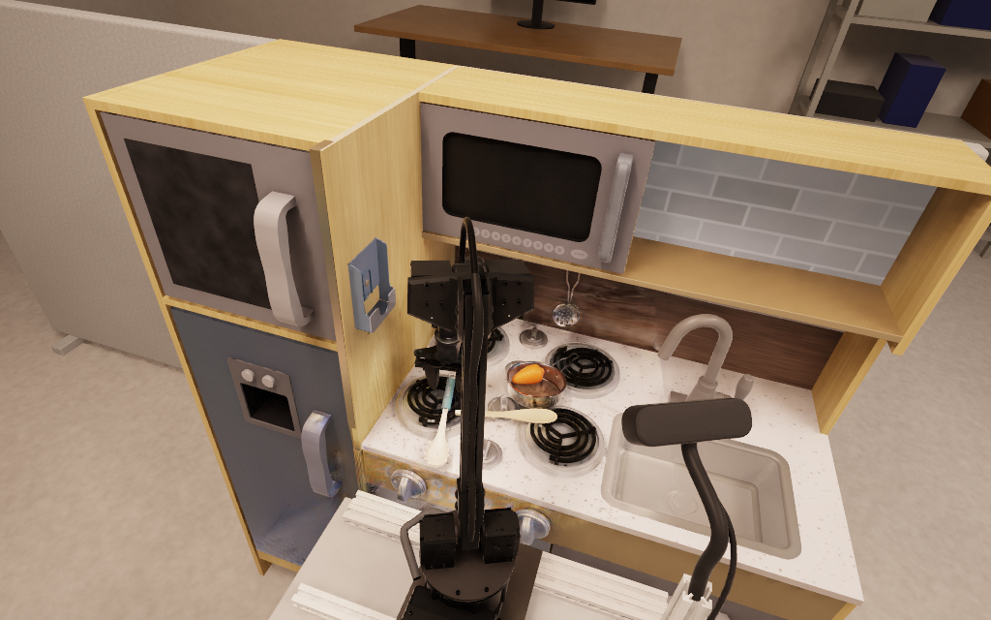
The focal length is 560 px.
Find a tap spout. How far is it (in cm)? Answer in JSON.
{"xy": [667, 347], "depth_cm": 82.0}
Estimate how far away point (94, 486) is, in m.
1.41
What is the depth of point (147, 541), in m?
1.31
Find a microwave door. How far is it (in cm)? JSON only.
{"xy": [526, 173], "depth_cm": 75.8}
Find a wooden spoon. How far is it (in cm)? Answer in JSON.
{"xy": [543, 416], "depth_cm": 86.3}
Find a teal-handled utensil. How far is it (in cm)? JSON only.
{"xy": [436, 448], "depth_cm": 81.7}
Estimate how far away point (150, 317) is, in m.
1.62
